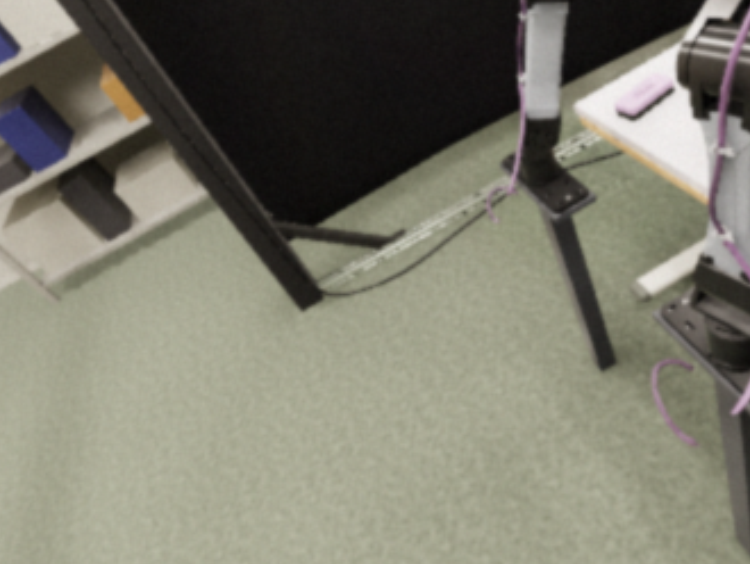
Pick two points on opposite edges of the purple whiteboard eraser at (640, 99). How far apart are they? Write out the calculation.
True size ≈ 11.8 cm
Endpoints: (620, 115), (671, 77)
Size in pixels = √((671 - 620)² + (115 - 77)²) = 64 px
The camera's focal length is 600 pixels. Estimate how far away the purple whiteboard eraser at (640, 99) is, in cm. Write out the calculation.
Depth = focal length · true size / size in pixels = 600 · 11.8 / 64 = 110.6 cm
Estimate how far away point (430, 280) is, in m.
1.877
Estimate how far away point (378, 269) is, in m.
2.015
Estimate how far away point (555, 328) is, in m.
1.565
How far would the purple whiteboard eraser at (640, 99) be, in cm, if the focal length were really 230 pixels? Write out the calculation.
Depth = focal length · true size / size in pixels = 230 · 11.8 / 64 = 42.4 cm
